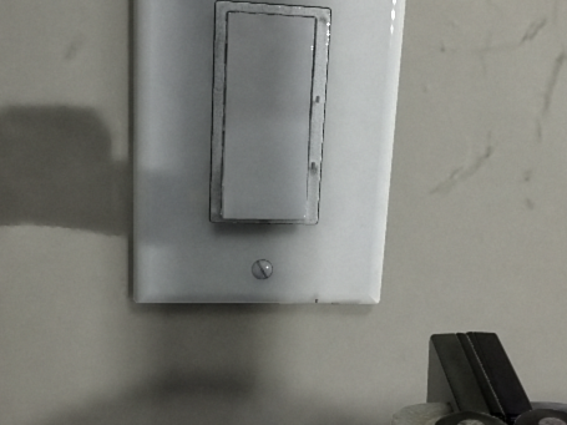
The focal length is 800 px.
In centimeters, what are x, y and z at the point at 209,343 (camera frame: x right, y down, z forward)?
(-2.4, 4.3, 26.9)

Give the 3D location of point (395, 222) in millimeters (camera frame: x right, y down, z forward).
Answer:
(37, 3, 261)

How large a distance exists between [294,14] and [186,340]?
4.41 inches

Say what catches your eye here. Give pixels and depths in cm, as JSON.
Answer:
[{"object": "light switch rocker", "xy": [272, 74], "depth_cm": 23.5}]

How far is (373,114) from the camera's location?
0.242 m

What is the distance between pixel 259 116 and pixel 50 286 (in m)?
0.086

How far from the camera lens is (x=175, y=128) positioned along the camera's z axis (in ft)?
0.786

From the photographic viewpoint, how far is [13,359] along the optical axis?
0.871ft

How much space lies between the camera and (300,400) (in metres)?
0.278

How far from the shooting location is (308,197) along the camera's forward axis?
0.248 metres

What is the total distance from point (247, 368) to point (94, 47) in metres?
0.115

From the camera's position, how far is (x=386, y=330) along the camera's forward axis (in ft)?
0.895

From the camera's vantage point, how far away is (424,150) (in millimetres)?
254

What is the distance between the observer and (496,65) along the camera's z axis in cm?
24.8
